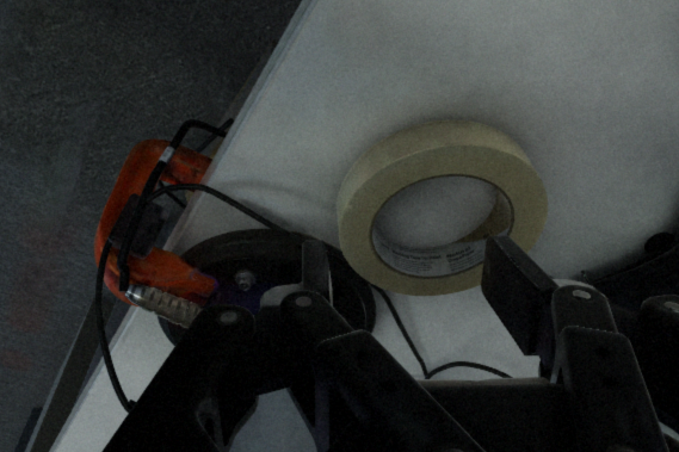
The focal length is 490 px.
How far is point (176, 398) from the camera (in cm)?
9.2
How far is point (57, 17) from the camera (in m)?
0.953
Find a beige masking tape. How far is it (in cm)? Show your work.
Pixel: (522, 220)
Endpoints: (350, 265), (523, 150)
Size in the image = sqrt((523 - 350)^2 + (265 - 150)^2) = 208 px
Real size: about 11.6 cm
Distance = focal length * real size / size in the image = 490 * 11.6 / 208 = 27.3 cm
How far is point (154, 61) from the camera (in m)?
1.008
